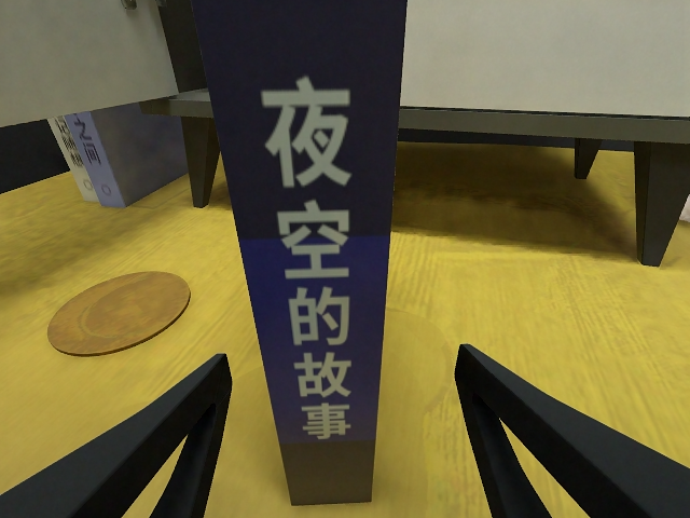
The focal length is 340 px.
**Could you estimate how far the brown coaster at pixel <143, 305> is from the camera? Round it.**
roughly 28 cm

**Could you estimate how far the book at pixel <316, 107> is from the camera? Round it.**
roughly 7 cm

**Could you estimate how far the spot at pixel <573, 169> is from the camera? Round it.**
roughly 57 cm

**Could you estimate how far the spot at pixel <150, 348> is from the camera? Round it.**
roughly 25 cm

